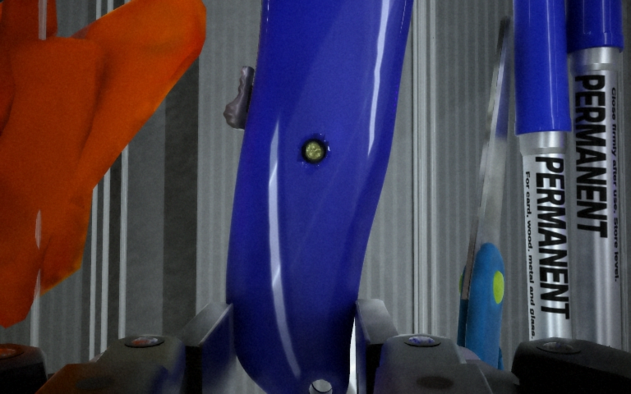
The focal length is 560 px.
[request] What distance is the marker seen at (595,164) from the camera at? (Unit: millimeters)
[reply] Close to 174 millimeters.
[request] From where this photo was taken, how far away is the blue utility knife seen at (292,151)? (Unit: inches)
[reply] That's 4.8 inches.
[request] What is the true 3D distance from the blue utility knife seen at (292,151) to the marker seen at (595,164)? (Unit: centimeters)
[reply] It comes to 10.6 centimeters.
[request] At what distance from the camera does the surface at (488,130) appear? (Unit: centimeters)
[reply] 17.0 centimeters.
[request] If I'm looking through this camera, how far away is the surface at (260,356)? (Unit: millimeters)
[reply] Depth: 124 millimeters.
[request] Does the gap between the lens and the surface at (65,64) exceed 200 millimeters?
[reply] no
